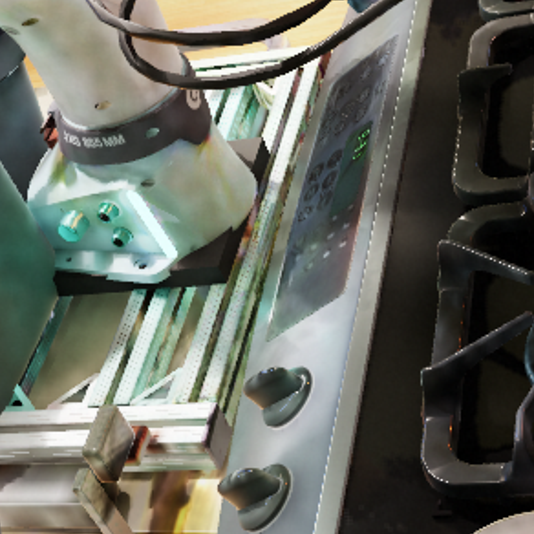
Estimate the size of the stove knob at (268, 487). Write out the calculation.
True size ≈ 4.1 cm
Opposite edges: (238, 508), (292, 471)
Apparent size = √((292 - 238)² + (508 - 471)²) = 65 px
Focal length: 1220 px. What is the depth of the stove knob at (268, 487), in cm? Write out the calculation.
Depth = focal length × true size / apparent size = 1220 × 4.1 / 65 = 77.0 cm
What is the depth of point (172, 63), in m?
0.983
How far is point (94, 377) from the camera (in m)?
1.008
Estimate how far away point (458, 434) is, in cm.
69.8
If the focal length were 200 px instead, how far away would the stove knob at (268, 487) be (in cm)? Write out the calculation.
Depth = focal length × true size / apparent size = 200 × 4.1 / 65 = 12.6 cm
